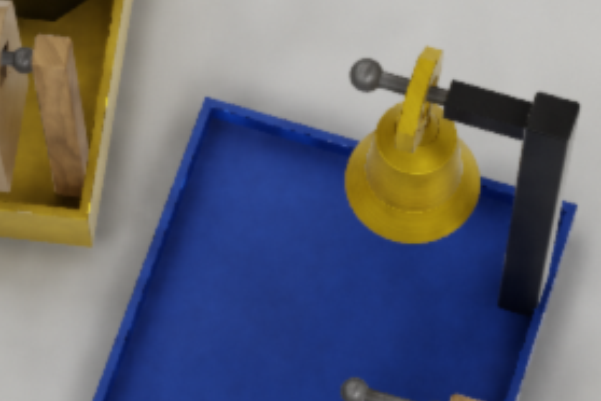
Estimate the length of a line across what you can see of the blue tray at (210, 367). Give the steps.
Real size ~ 11.6 cm
Opposite edges: (155, 233), (532, 351)
Apparent size = sqrt((532 - 155)**2 + (351 - 233)**2) = 395 px
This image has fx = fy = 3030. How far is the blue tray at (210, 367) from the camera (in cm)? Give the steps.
Distance from the camera = focal length * real size / apparent size = 3030 * 11.6 / 395 = 89.0 cm
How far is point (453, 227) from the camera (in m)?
0.84
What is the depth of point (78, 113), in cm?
86.1
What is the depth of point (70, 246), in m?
0.91
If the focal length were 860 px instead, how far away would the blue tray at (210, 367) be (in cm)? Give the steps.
Distance from the camera = focal length * real size / apparent size = 860 * 11.6 / 395 = 25.3 cm
